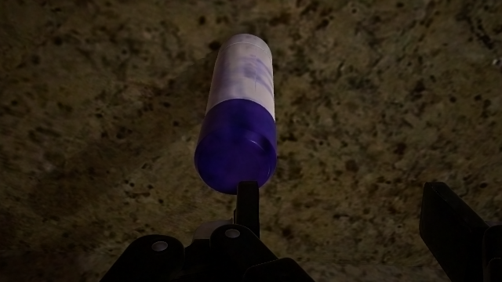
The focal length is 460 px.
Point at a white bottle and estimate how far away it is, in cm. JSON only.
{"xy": [252, 81], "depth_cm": 23.0}
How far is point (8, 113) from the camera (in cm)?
31.8
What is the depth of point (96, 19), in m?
0.279
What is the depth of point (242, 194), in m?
0.150
